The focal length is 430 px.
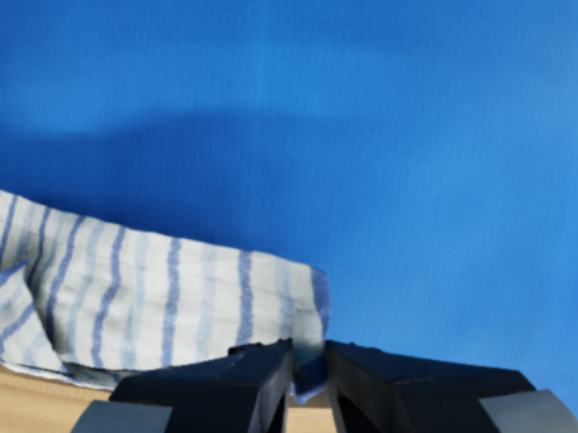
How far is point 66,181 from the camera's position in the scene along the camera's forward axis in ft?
0.74

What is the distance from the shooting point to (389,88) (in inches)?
8.21

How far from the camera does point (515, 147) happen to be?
209 mm

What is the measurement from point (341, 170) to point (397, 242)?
4.8 cm

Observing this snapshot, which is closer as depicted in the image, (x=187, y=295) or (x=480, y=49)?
(x=187, y=295)

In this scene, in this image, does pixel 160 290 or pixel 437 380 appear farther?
pixel 160 290

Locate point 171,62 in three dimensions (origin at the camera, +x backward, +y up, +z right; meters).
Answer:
(-0.211, 0.083, -0.062)

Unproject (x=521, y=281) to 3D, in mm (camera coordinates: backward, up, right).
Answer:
(-221, -37, 136)

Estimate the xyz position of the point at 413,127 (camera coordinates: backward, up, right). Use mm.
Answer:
(-211, 46, 64)

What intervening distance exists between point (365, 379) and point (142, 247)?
0.11 m

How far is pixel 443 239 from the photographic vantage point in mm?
220

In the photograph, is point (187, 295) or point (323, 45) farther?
point (323, 45)

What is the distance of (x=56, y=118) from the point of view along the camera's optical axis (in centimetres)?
21.9

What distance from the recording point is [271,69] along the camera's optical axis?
21.0 centimetres

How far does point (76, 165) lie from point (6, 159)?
0.179ft

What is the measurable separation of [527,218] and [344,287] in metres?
0.11

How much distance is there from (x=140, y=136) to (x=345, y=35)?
121 millimetres

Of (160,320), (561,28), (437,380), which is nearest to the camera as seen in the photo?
(437,380)

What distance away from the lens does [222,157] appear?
0.717 feet

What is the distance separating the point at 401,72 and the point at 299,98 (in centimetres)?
5.5

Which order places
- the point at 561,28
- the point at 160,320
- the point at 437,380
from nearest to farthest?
the point at 437,380, the point at 160,320, the point at 561,28

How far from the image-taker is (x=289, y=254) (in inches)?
8.89

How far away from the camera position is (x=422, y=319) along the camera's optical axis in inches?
9.00
